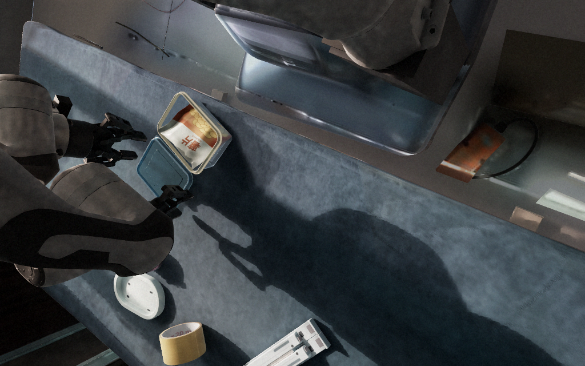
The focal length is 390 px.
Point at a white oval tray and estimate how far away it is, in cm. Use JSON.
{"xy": [139, 293], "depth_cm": 94.5}
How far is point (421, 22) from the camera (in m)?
0.56
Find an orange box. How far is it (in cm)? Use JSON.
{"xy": [476, 154], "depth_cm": 119.3}
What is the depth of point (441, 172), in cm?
124.8
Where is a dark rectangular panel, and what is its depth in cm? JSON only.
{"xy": [556, 71], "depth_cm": 111.4}
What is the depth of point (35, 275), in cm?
51.2
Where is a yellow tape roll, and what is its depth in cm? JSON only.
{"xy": [183, 349], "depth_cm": 79.3}
